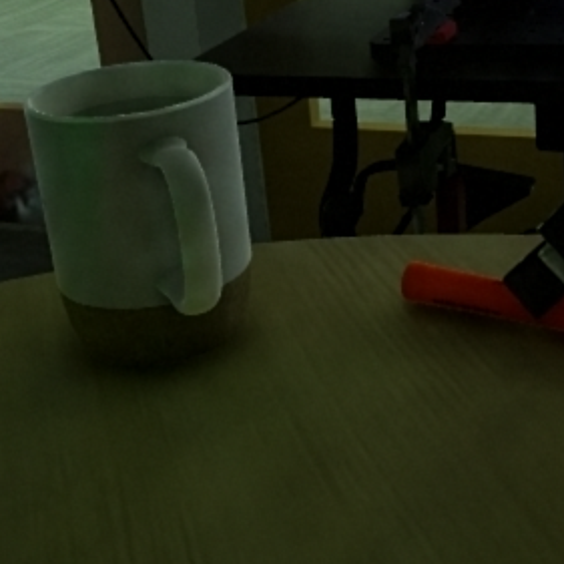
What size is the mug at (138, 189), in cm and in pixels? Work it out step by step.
Physical span ≈ 13.8 cm
Edges: (124, 64), (158, 364)
Apparent span = √((158 - 124)² + (364 - 64)²) = 302 px
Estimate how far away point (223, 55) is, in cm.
95.8
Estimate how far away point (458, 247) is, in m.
0.619
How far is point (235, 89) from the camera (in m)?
0.901
